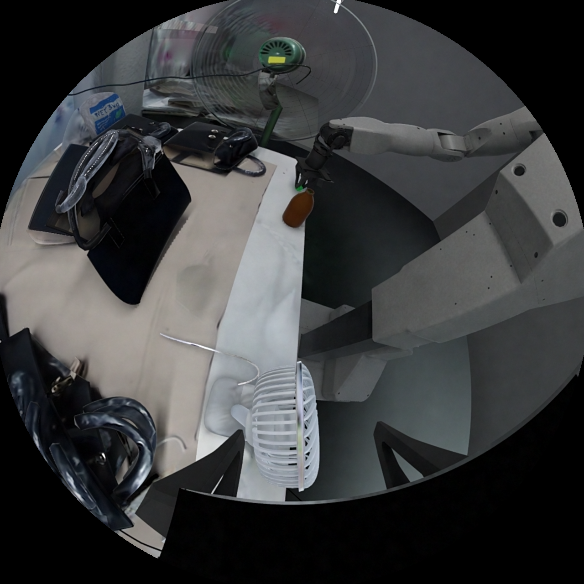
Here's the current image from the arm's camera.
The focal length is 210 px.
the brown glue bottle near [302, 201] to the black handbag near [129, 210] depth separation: 8.7 inches
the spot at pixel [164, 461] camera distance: 8.7 inches
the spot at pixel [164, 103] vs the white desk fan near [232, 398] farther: The spot at pixel [164, 103]
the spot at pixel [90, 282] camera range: 10.9 inches
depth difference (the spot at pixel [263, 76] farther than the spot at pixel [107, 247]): 6.6 inches
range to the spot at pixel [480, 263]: 10.5 inches
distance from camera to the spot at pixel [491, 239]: 9.7 inches
